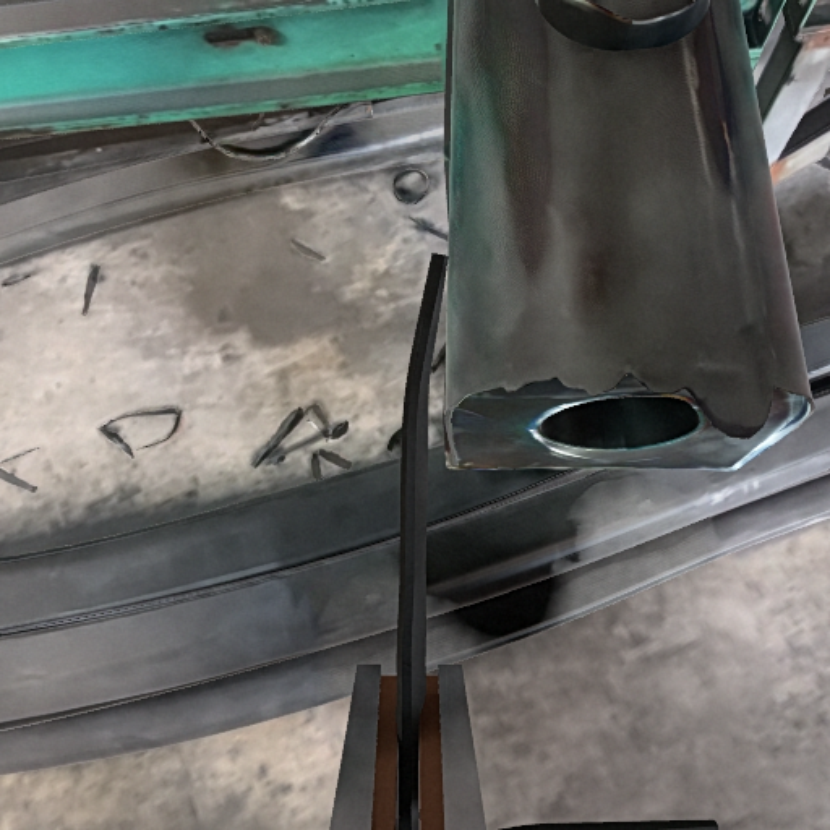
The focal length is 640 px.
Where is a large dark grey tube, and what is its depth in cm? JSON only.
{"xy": [663, 334], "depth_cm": 21.4}
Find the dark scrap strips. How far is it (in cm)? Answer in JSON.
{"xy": [292, 422], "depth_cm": 117.2}
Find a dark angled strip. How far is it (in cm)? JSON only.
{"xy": [409, 660], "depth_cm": 8.6}
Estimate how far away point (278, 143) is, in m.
1.34
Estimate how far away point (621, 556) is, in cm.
94.7
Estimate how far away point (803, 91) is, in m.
0.62
